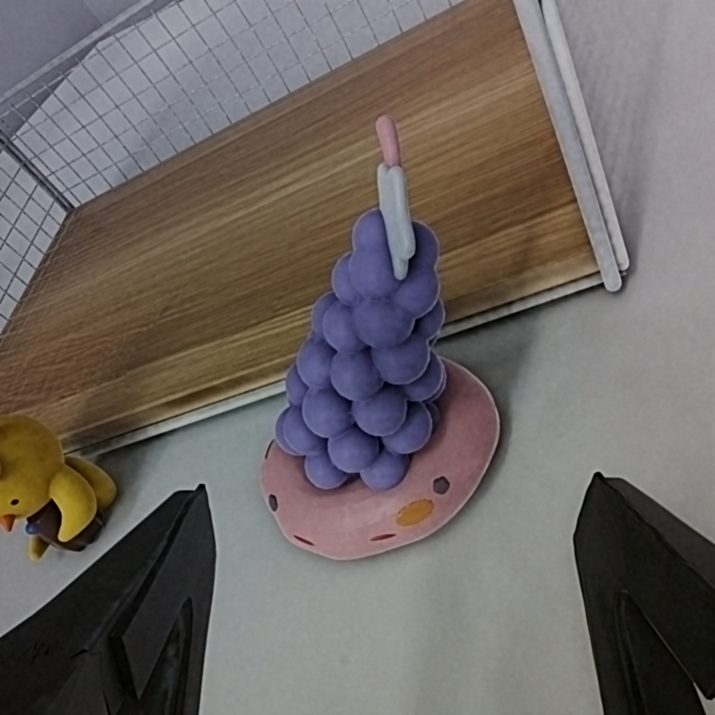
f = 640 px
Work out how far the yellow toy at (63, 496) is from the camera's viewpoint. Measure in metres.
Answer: 0.204 metres
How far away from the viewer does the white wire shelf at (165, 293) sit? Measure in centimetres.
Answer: 27.0 centimetres
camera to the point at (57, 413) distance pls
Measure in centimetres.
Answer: 25.5 centimetres
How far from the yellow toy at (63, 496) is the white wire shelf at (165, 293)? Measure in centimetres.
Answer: 9.8 centimetres
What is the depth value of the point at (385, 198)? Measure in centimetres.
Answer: 11.6 centimetres
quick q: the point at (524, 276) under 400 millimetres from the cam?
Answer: Yes
